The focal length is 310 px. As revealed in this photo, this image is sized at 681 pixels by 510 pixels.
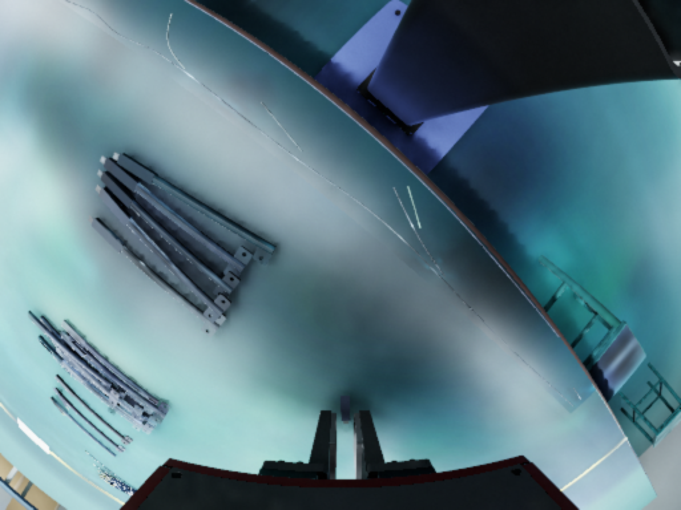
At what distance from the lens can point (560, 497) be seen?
0.200ft

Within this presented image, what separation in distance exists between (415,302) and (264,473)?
10.7cm

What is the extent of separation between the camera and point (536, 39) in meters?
0.159

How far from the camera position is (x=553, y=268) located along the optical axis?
86.6 cm

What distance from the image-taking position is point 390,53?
408 millimetres

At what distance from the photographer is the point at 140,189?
0.407ft

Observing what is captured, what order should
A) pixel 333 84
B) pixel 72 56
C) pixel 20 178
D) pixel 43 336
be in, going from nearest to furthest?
pixel 72 56
pixel 20 178
pixel 43 336
pixel 333 84

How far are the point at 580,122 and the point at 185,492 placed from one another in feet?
4.209

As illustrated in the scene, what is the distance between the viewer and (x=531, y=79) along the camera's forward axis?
0.689 ft

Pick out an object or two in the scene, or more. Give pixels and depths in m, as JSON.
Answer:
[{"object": "rod", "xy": [141, 169], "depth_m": 0.120}]

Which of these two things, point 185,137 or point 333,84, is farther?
point 333,84

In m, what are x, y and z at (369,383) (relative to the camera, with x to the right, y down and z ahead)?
(0.017, 0.075, 0.168)

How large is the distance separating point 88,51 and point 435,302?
23.5 centimetres

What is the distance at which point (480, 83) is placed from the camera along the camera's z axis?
292 millimetres

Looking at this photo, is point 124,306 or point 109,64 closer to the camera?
point 109,64

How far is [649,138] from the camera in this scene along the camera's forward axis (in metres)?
0.777

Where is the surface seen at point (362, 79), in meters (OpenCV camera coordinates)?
(0.060, -0.481, 0.740)
